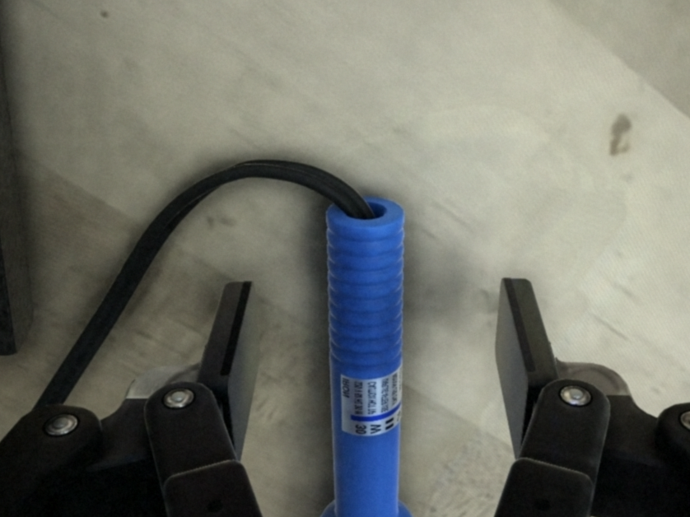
Prompt: camera to the blue soldering iron @ (x=373, y=272) distance pls
(Unit: cm) No need to be exact.
Response: 17 cm.

Prompt: Depth-wise, which is further back, the point at (x=38, y=5) or the point at (x=267, y=290)?
Response: The point at (x=267, y=290).

Prompt: How far back from the lens is the point at (x=82, y=367) (cm)? No need to be exact.
Response: 19 cm.

